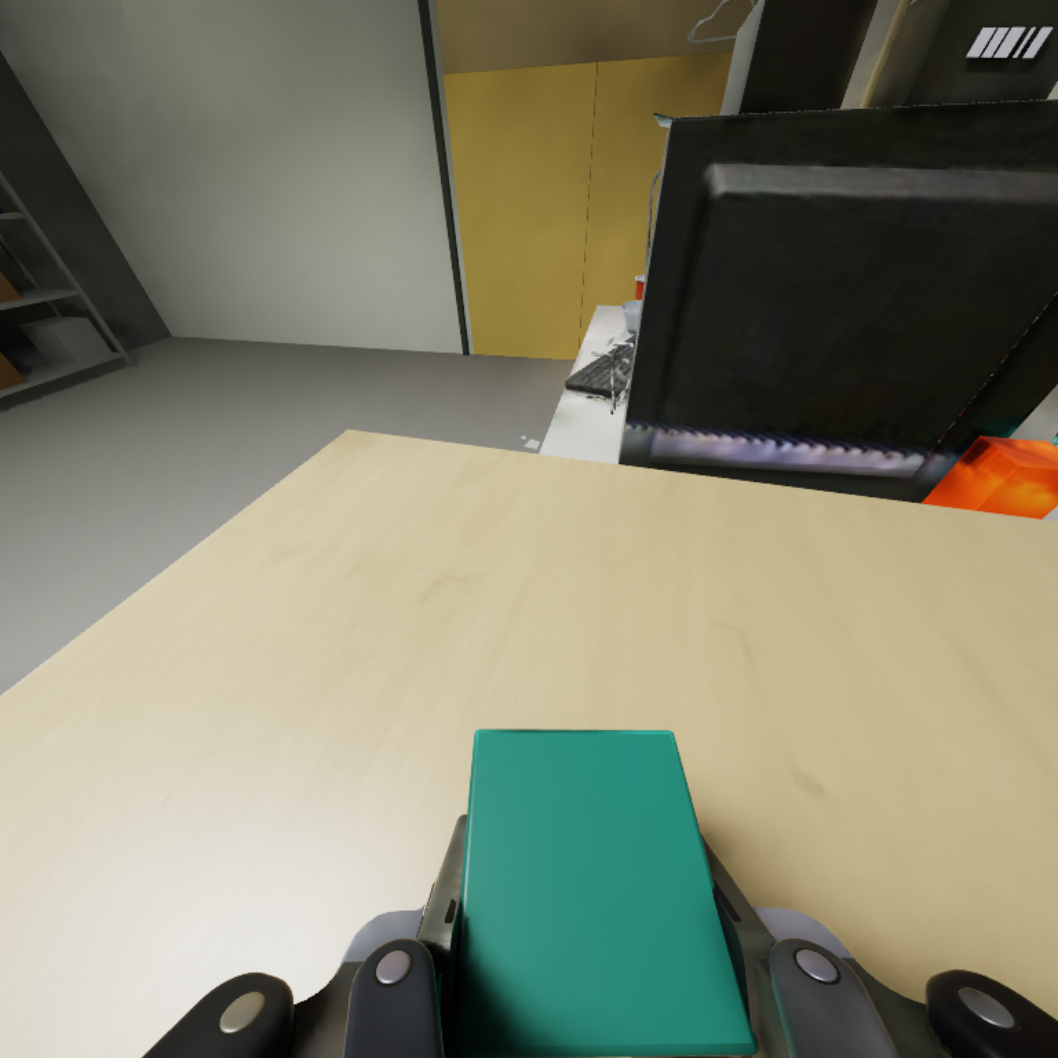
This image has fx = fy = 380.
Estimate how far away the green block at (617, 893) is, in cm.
7.4
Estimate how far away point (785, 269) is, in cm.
40.1
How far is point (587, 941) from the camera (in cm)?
6.9
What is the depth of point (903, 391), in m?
0.45
